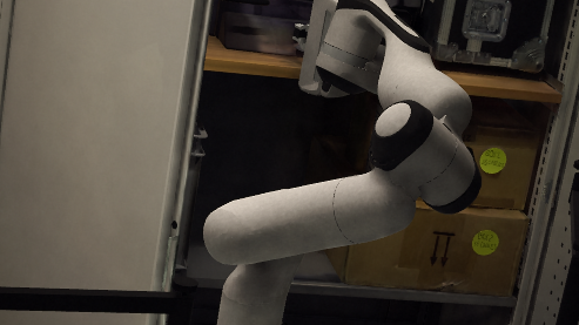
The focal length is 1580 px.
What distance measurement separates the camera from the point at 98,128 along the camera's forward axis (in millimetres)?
2943

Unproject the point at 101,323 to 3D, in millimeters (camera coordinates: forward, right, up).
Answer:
(2970, -353, -302)

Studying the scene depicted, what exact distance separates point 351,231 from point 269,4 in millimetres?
1023

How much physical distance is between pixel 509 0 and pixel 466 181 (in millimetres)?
1123

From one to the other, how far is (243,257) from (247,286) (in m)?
0.11

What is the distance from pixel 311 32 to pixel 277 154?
1128 mm

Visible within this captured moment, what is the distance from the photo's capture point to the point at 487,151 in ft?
11.90

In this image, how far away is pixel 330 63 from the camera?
9.270ft

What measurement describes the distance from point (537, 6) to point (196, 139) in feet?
2.74

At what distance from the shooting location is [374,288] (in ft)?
11.89

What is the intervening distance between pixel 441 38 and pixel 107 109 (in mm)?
949

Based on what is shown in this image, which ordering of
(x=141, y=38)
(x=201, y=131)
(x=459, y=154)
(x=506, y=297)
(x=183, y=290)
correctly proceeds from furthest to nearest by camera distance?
(x=506, y=297) → (x=201, y=131) → (x=141, y=38) → (x=459, y=154) → (x=183, y=290)

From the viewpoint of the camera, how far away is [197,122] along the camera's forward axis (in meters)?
3.51

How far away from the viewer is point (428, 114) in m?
2.48

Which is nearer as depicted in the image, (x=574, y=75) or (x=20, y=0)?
(x=20, y=0)

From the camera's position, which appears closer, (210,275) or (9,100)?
(9,100)

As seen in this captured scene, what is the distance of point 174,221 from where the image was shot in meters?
2.78

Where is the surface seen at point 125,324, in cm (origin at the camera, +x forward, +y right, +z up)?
(290.3, -30.2, -29.8)

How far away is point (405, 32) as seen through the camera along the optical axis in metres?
2.70

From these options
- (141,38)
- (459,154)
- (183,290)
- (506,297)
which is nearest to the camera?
(183,290)

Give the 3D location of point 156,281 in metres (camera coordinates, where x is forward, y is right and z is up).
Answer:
(2.821, -0.237, -0.212)

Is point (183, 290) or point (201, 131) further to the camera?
point (201, 131)

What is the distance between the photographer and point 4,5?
3.18 meters
